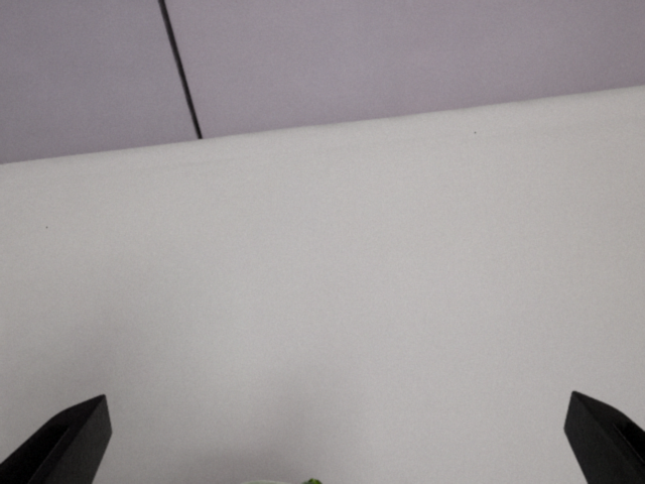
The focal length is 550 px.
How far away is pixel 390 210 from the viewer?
1.076 feet

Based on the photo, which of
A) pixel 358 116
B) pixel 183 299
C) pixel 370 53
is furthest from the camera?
pixel 358 116

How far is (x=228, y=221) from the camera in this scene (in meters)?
0.324

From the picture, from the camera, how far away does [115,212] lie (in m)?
0.327

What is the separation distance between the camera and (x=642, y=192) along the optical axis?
0.334m

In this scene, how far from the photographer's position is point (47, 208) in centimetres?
32.9

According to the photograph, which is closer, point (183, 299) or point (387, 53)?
point (183, 299)

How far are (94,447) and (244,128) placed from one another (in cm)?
27.4

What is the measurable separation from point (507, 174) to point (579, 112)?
0.078 meters

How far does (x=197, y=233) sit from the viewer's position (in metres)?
0.320

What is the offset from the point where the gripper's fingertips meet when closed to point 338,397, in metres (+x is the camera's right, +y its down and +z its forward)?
(0.004, 0.042, 0.157)

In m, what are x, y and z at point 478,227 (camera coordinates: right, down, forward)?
(0.091, -0.009, 0.322)

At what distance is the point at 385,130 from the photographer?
1.182 ft

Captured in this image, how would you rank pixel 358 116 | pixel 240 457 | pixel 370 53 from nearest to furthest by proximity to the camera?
pixel 240 457 < pixel 370 53 < pixel 358 116

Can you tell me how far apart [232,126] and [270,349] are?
5.86 inches

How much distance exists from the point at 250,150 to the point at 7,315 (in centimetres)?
16.6

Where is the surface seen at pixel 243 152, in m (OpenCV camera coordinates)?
(-0.050, -0.057, 0.351)

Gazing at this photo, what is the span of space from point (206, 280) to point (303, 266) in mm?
54

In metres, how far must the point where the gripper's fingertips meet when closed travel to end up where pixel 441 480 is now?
0.165

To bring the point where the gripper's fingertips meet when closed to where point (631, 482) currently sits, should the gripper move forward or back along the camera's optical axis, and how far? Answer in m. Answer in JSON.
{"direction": "back", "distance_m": 0.025}

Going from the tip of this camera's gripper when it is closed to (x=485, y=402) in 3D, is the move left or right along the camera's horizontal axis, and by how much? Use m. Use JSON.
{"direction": "right", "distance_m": 0.076}

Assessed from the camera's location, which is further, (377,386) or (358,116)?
(358,116)

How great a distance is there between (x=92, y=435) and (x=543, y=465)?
220 mm

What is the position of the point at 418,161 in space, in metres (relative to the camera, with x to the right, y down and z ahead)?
(0.061, -0.050, 0.347)

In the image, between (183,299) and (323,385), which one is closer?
(323,385)

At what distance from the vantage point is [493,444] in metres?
0.259

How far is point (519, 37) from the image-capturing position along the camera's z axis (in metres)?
0.326
